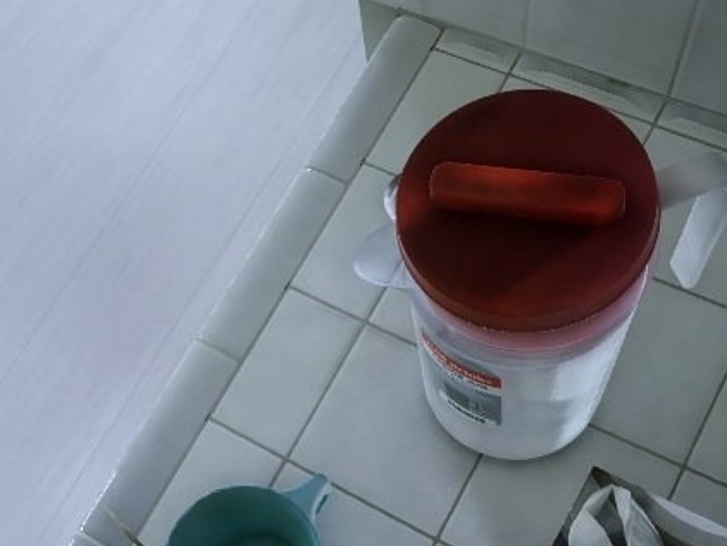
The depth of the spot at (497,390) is 21.3 inches.
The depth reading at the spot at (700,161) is 20.6 inches.
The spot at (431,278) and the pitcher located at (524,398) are 4.6 inches apart.
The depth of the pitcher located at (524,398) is 21.6 inches.
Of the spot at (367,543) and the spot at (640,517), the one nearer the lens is the spot at (640,517).
